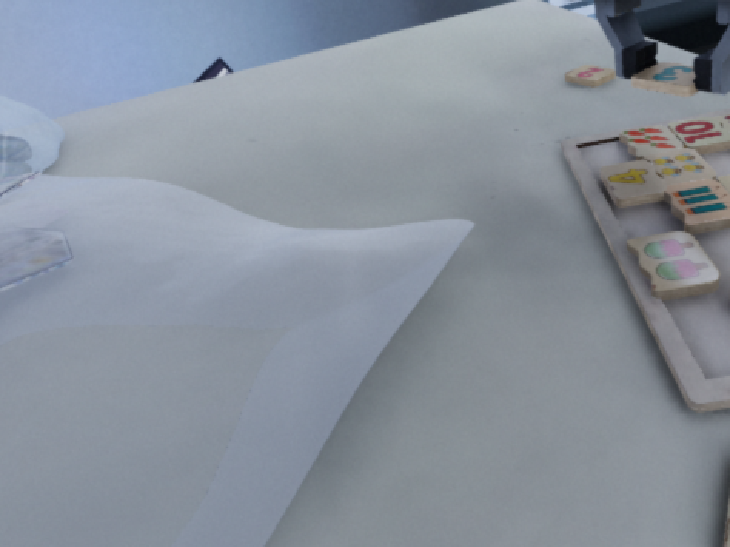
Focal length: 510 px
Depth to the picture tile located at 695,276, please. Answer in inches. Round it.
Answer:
about 7 inches
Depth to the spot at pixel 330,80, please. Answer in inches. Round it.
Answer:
about 23 inches
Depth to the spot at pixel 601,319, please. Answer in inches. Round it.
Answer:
about 8 inches
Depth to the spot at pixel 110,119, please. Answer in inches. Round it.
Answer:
about 26 inches
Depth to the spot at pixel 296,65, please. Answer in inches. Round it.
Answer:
about 26 inches
